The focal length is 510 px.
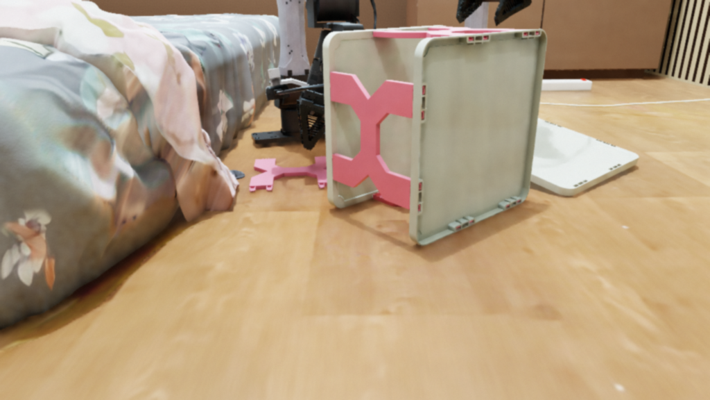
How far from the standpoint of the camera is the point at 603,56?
6.514 feet

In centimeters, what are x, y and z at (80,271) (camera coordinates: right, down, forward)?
(-31.6, 8.2, 59.1)

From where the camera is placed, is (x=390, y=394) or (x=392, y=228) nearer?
(x=390, y=394)

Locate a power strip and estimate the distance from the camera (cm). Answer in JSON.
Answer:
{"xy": [569, 87], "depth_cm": 179.5}

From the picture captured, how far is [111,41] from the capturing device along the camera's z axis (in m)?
0.620

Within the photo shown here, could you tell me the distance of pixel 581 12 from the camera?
6.324ft

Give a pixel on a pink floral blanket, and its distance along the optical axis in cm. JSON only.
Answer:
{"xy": [170, 121], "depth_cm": 71.0}

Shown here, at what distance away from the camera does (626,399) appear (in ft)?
1.402

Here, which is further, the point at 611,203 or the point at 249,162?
the point at 249,162

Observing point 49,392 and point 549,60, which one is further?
point 549,60

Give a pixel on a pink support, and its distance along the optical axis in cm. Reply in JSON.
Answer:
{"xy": [342, 85], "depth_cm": 71.7}

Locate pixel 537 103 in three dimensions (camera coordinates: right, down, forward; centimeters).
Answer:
(28.0, -14.9, 78.8)

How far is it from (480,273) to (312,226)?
0.857 feet

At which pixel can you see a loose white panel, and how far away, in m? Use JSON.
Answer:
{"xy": [566, 151], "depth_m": 0.992}

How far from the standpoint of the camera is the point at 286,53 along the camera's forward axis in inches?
43.45

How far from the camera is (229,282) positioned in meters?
0.612

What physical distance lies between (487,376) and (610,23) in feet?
6.233

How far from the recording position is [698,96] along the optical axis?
1695 millimetres

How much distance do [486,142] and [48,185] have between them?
0.550 meters

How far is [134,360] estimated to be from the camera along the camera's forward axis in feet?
1.582

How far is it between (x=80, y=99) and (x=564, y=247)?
2.016 ft
